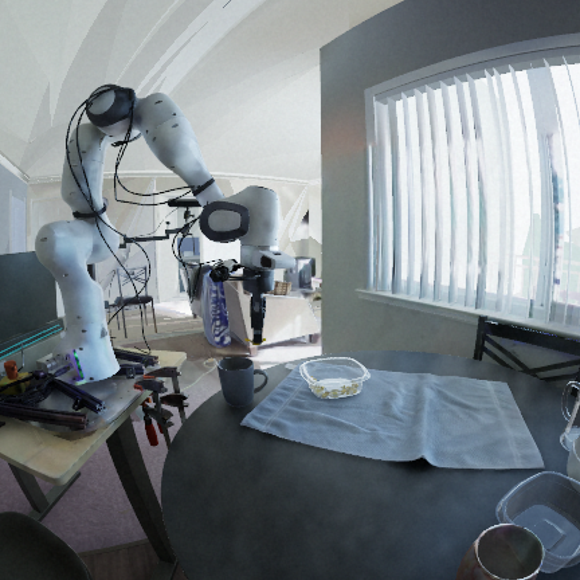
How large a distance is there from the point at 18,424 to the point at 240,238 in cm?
69.9

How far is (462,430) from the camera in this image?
55.1cm

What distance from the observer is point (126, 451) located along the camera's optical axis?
69.3 cm

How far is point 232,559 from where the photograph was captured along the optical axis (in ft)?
0.97

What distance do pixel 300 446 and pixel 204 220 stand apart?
0.50 m

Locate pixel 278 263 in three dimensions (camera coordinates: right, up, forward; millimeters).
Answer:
(-23, 53, 623)

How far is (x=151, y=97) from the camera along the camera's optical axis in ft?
1.83

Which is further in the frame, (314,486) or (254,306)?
(254,306)

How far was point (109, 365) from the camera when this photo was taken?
670mm

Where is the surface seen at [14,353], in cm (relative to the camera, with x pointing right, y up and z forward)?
(-82.9, -18.1, 64.9)

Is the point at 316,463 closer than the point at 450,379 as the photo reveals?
Yes

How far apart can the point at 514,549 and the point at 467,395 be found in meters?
0.53

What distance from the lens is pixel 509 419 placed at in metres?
0.55

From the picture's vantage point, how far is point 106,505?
1.02m

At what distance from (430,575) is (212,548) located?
0.29 meters

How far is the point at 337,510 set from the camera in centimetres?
38.7

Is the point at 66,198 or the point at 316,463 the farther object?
the point at 66,198
